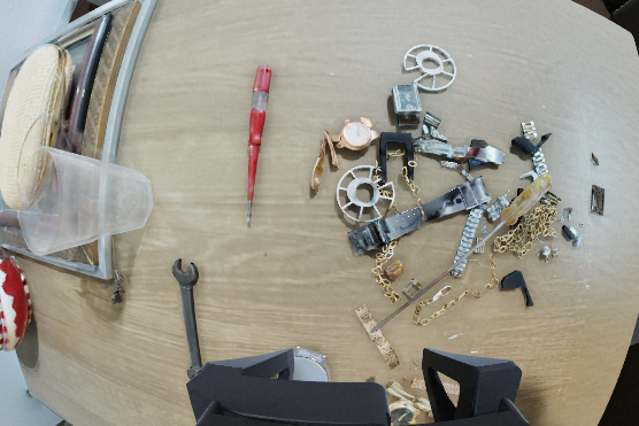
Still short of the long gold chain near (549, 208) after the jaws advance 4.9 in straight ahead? Nope
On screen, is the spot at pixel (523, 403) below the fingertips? Yep.
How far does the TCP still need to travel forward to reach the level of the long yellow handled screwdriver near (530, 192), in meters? Estimated 0.054 m.
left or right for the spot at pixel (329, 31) Easy: left.
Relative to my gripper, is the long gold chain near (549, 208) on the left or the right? Right.
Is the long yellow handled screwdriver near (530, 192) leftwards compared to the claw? Nope
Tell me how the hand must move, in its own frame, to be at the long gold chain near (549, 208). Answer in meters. Move the gripper 0.172 m right, 0.093 m up and 0.064 m forward.
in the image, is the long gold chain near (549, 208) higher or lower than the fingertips The long gold chain near (549, 208) is higher in the image.
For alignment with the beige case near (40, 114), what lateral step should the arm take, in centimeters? Close to 33.3 cm left.
